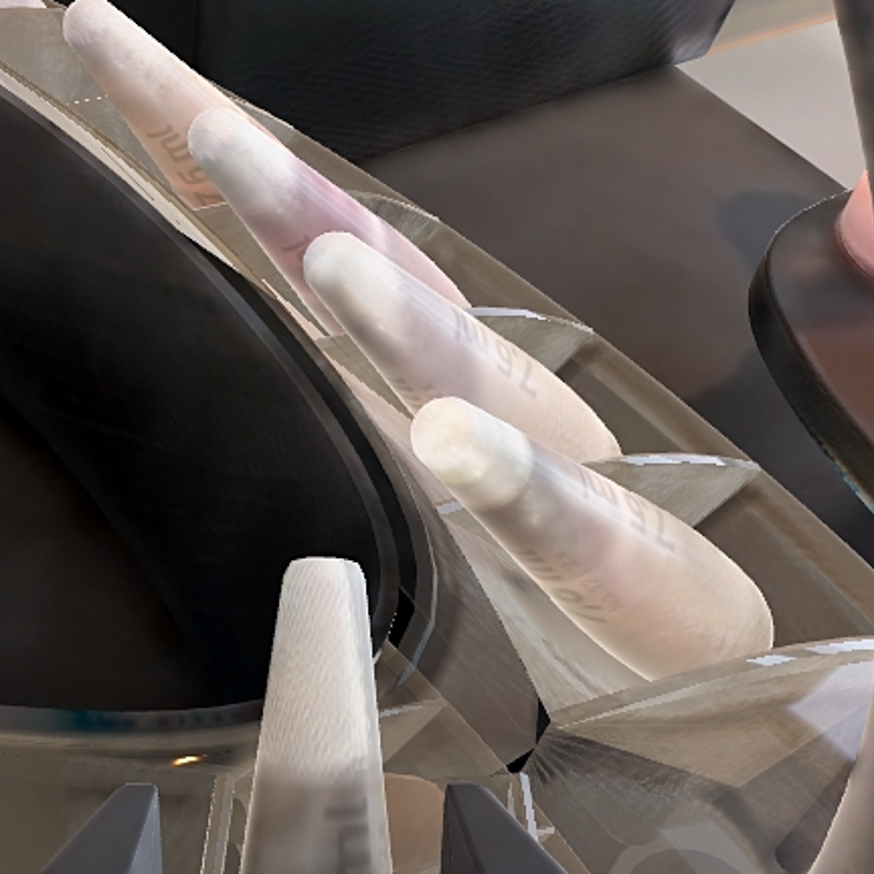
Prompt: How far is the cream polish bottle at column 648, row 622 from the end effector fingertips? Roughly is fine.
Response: The gap is 9 centimetres.

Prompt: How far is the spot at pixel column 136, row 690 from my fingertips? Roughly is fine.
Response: About 9 centimetres.

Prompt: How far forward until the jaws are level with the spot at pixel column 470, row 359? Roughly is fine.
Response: Something like 9 centimetres.

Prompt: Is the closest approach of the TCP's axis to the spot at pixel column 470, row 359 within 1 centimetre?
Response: No

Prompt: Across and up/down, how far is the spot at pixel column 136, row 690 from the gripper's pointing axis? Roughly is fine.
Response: Move 2 centimetres to the left and 4 centimetres down.

